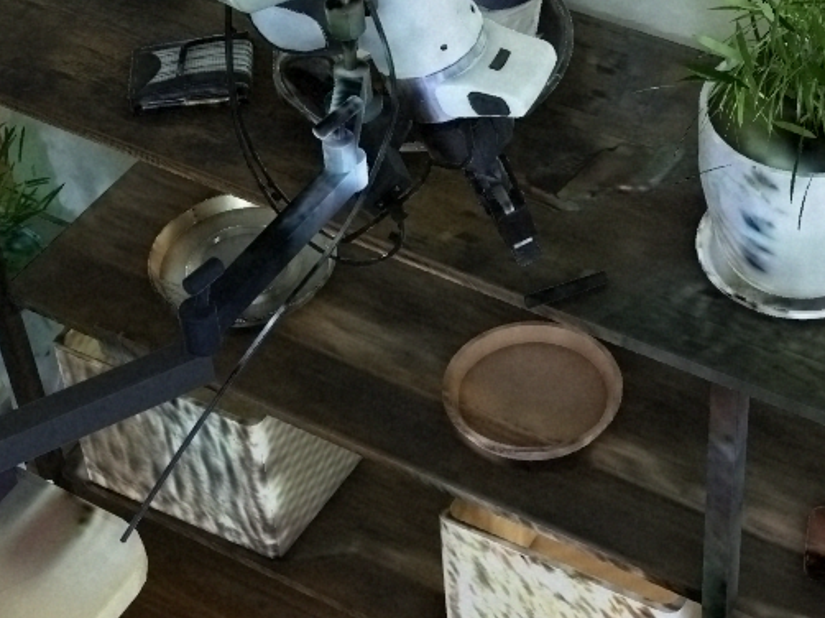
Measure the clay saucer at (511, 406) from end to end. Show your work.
Actual size ≈ 18.0 cm
Edge pixels: (442, 390), (622, 390)
Size in pixels = 622 − 442 = 180 px
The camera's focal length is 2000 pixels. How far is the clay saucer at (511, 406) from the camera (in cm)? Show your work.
Depth = focal length × actual size ÷ size in pixels = 2000 × 18.0 ÷ 180 = 200.0 cm
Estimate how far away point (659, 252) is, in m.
1.679
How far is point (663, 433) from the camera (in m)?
1.973
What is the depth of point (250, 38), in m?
1.899
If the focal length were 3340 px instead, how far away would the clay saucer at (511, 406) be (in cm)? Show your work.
Depth = focal length × actual size ÷ size in pixels = 3340 × 18.0 ÷ 180 = 334.0 cm
